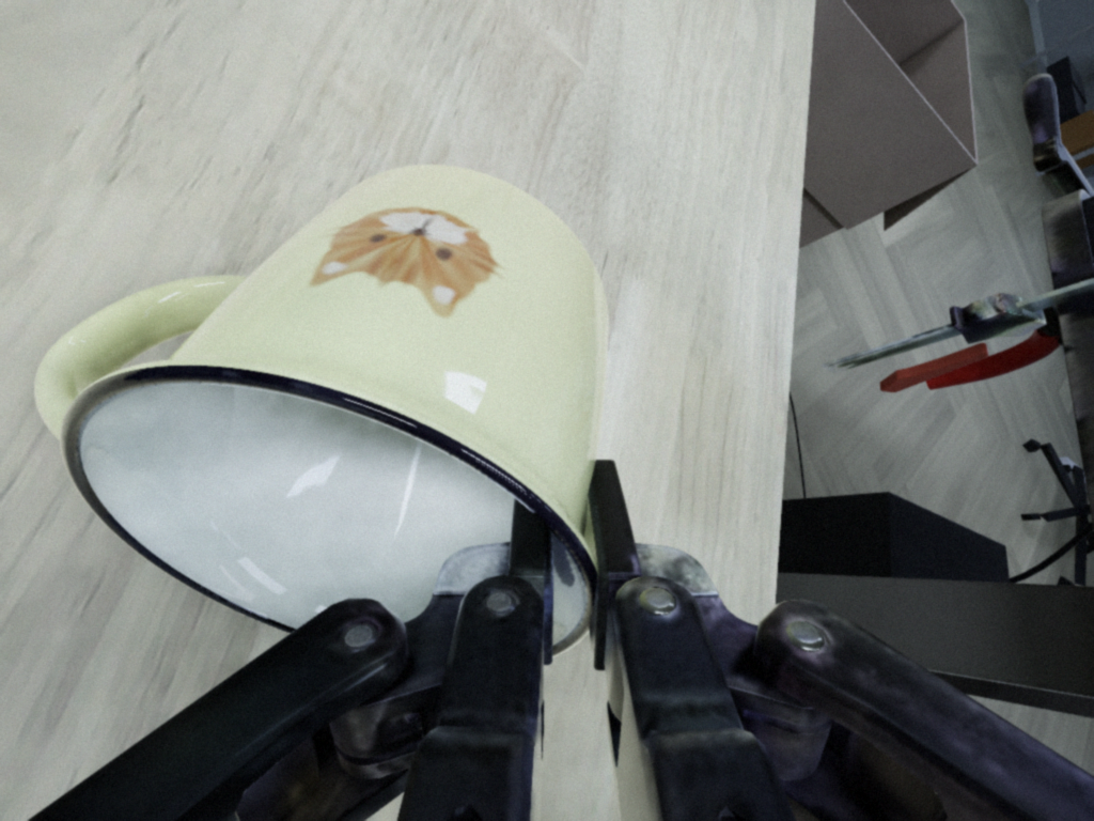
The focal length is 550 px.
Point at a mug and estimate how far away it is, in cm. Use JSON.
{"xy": [276, 466], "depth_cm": 13.8}
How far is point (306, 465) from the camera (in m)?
0.146
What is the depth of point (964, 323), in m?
0.454
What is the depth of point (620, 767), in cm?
7.4
